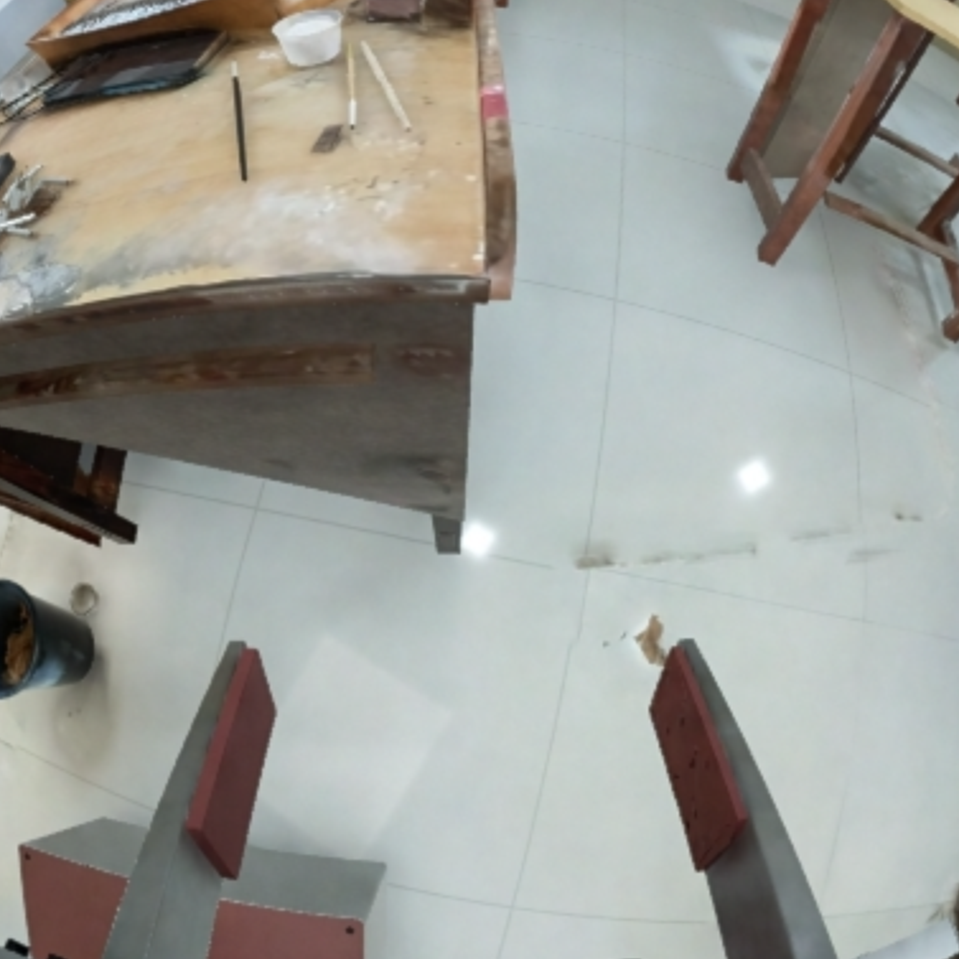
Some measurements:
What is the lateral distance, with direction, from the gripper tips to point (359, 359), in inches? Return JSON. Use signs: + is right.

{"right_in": -2.1}

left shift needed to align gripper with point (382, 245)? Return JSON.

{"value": true}

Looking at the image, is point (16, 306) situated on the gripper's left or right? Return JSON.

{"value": "left"}

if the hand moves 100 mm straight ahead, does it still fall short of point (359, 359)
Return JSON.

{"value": true}

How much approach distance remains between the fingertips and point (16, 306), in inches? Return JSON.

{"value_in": 8.6}

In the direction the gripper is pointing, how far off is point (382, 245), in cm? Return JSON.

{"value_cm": 21.7}

